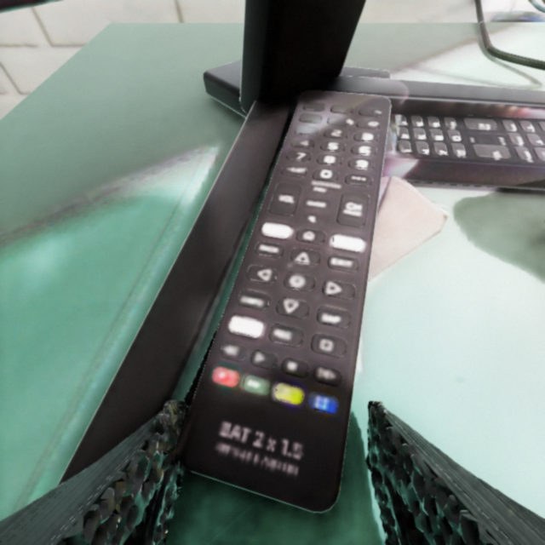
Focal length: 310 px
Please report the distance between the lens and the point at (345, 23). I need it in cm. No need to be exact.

15 centimetres

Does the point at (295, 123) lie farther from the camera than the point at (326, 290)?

yep

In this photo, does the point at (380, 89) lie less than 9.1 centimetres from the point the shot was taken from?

nope

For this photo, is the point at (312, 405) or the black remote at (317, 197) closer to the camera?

the point at (312, 405)

